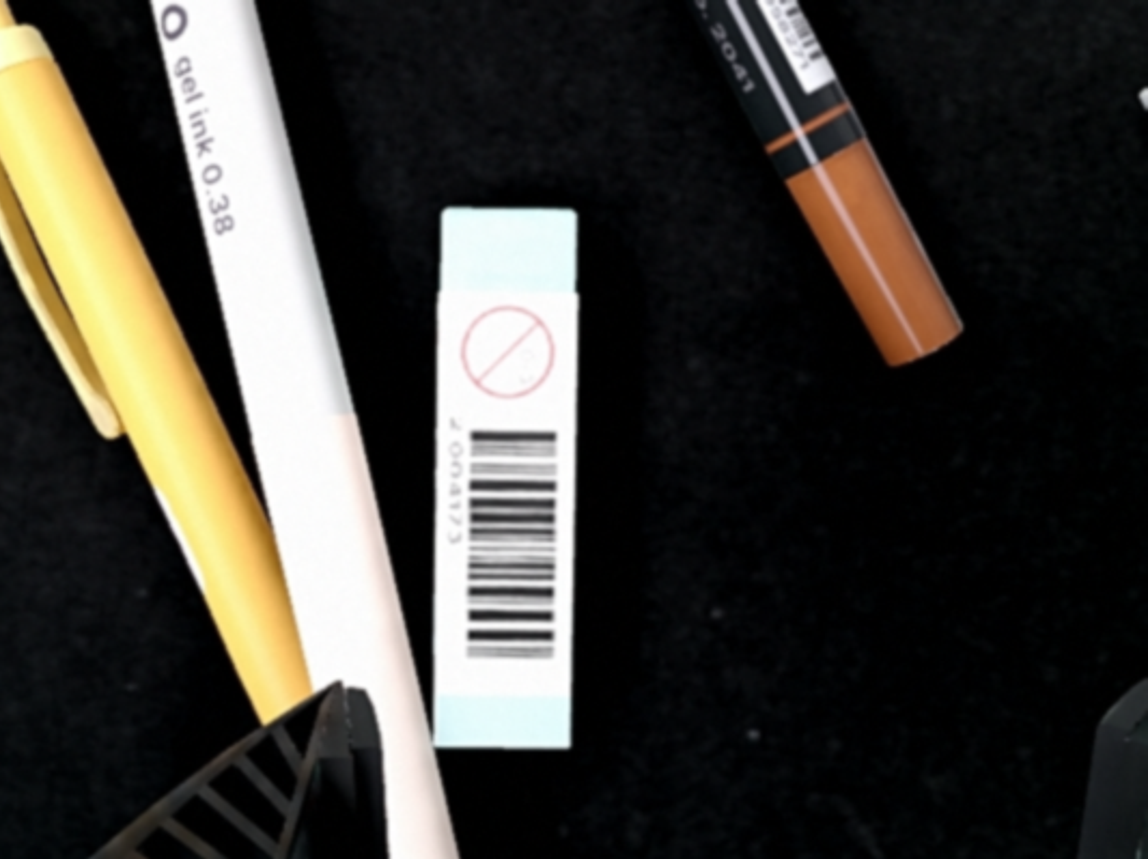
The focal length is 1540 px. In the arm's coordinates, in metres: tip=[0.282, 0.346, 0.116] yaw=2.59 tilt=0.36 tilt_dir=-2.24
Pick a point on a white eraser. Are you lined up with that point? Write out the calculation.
White eraser: pixel (533, 427)
Going straight down, the gripper lands at: (551, 624)
Offset right in the picture ≈ -0.001 m
Offset up in the picture ≈ 0.021 m
Picture right, in the arm's axes = (cos(yaw), sin(yaw)) = (cos(2.59), sin(2.59)) = (-0.852, 0.524)
Picture up, in the arm's axes = (-sin(yaw), cos(yaw)) = (-0.524, -0.852)
Move = offset right × picture right + offset up × picture up = -0.001 × (-0.852, 0.524) + 0.021 × (-0.524, -0.852) = (-0.010, -0.018) m
New position = tip + move = (0.282, 0.346) + (-0.010, -0.018) = (0.272, 0.328) m
Length of the move = √((-0.010)² + (-0.018)²) = 0.021 m
Lined up (within 0.02 m)? 0.021 ≥ 0.02, so no
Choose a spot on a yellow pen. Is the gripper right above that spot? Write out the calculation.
Yellow pen: pixel (149, 397)
Going straight down, the gripper lands at: (551, 624)
Offset right in the picture ≈ -0.044 m
Offset up in the picture ≈ 0.026 m
Picture right, in the arm's axes = (cos(yaw), sin(yaw)) = (cos(2.59), sin(2.59)) = (-0.852, 0.524)
Picture up, in the arm's axes = (-sin(yaw), cos(yaw)) = (-0.524, -0.852)
Move = offset right × picture right + offset up × picture up = -0.044 × (-0.852, 0.524) + 0.026 × (-0.524, -0.852) = (0.024, -0.045) m
New position = tip + move = (0.282, 0.346) + (0.024, -0.045) = (0.306, 0.301) m
Length of the move = √(0.024² + (-0.045)²) = 0.051 m
Lined up (within 0.02 m)? 0.051 ≥ 0.02, so no
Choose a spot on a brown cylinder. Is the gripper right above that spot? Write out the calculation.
Brown cylinder: pixel (873, 263)
Going straight down, the gripper lands at: (551, 624)
Offset right in the picture ≈ 0.037 m
Offset up in the picture ≈ 0.038 m
Picture right, in the arm's axes = (cos(yaw), sin(yaw)) = (cos(2.59), sin(2.59)) = (-0.852, 0.524)
Picture up, in the arm's axes = (-sin(yaw), cos(yaw)) = (-0.524, -0.852)
Move = offset right × picture right + offset up × picture up = 0.037 × (-0.852, 0.524) + 0.038 × (-0.524, -0.852) = (-0.051, -0.013) m
New position = tip + move = (0.282, 0.346) + (-0.051, -0.013) = (0.231, 0.333) m
Length of the move = √((-0.051)² + (-0.013)²) = 0.053 m
Lined up (within 0.02 m)? 0.053 ≥ 0.02, so no
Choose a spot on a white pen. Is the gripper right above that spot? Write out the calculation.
White pen: pixel (250, 248)
Going straight down, the gripper lands at: (551, 624)
Offset right in the picture ≈ -0.032 m
Offset up in the picture ≈ 0.042 m
Picture right, in the arm's axes = (cos(yaw), sin(yaw)) = (cos(2.59), sin(2.59)) = (-0.852, 0.524)
Picture up, in the arm's axes = (-sin(yaw), cos(yaw)) = (-0.524, -0.852)
Move = offset right × picture right + offset up × picture up = -0.032 × (-0.852, 0.524) + 0.042 × (-0.524, -0.852) = (0.005, -0.053) m
New position = tip + move = (0.282, 0.346) + (0.005, -0.053) = (0.287, 0.293) m
Length of the move = √(0.005² + (-0.053)²) = 0.053 m
Lined up (within 0.02 m)? 0.053 ≥ 0.02, so no
